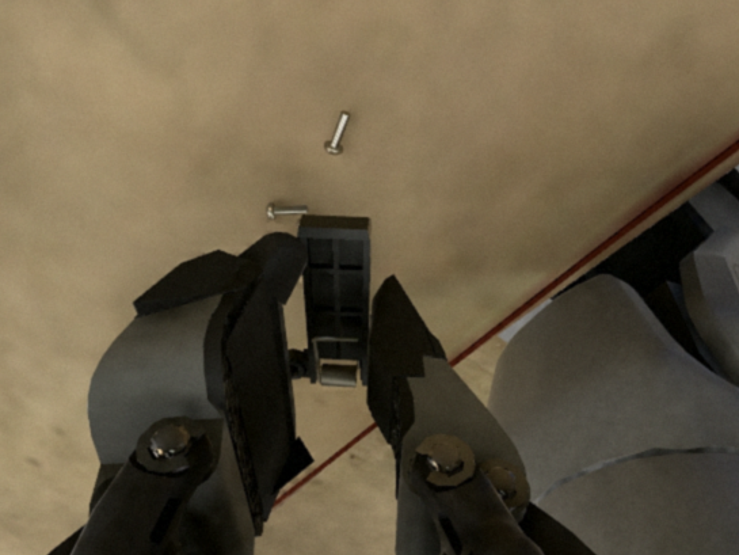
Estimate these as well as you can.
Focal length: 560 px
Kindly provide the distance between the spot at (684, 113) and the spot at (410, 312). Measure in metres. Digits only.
0.077
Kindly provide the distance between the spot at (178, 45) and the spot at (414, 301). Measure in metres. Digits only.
0.091
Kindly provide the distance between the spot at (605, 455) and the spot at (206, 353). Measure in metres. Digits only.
0.289
